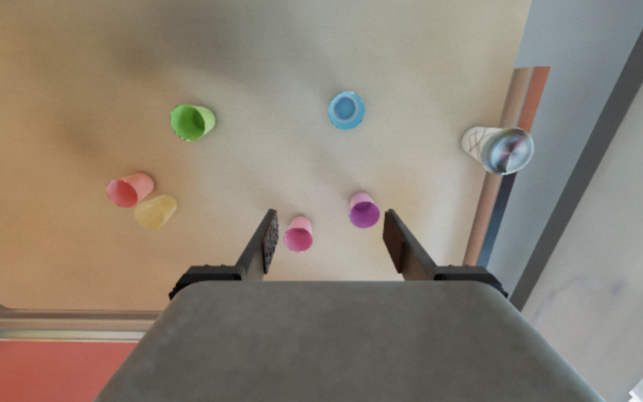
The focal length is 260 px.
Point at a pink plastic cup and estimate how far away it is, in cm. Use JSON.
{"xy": [298, 241], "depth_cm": 70.9}
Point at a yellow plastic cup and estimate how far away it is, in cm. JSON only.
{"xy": [166, 206], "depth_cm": 66.3}
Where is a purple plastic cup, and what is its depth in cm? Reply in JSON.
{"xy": [365, 217], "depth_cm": 67.8}
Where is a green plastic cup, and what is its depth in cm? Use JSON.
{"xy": [194, 121], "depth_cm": 62.2}
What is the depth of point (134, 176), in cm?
64.8
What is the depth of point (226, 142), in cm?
64.8
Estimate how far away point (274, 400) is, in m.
0.07
